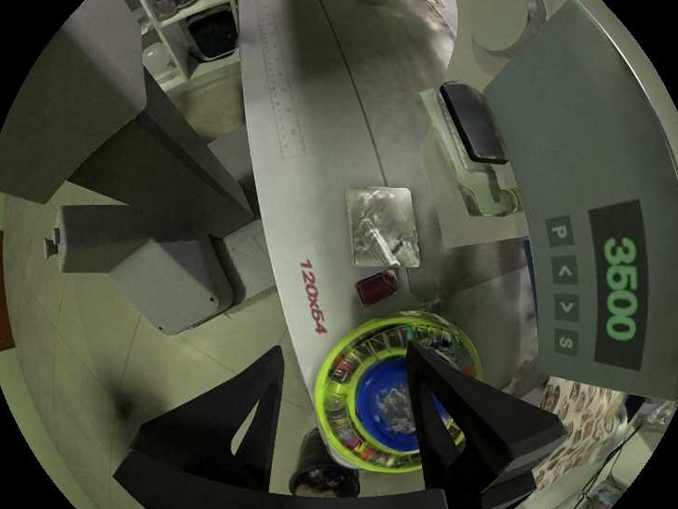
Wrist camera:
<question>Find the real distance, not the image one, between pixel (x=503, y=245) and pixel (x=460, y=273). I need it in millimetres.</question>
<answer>Roughly 62 millimetres.</answer>
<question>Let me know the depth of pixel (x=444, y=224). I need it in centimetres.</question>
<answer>Roughly 20.3 centimetres.</answer>
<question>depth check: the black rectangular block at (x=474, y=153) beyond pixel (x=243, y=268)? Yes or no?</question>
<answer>No.</answer>
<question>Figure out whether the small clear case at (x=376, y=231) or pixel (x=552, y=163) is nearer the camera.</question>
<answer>Pixel (x=552, y=163).</answer>
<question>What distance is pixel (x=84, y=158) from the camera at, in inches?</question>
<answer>Roughly 5.0 inches.</answer>
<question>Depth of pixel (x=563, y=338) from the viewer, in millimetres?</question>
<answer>Roughly 76 millimetres.</answer>
